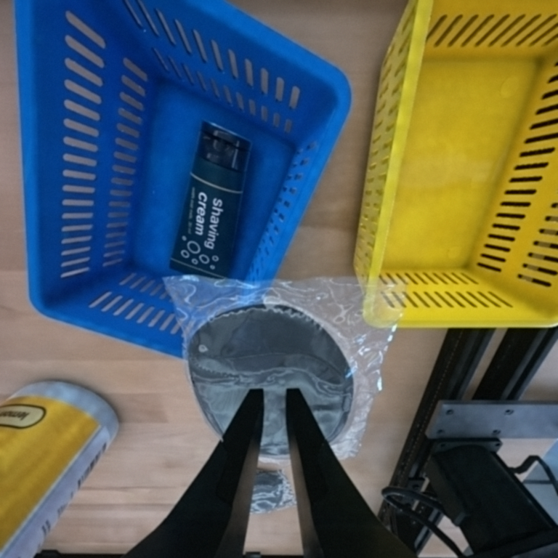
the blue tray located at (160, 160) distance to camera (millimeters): 132
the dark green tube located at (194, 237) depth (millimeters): 137
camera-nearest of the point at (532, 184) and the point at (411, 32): point at (411, 32)
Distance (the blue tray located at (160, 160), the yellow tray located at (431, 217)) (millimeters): 190
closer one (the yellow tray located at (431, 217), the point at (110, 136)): point at (110, 136)
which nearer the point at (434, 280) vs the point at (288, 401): point at (288, 401)
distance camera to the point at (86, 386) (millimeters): 214
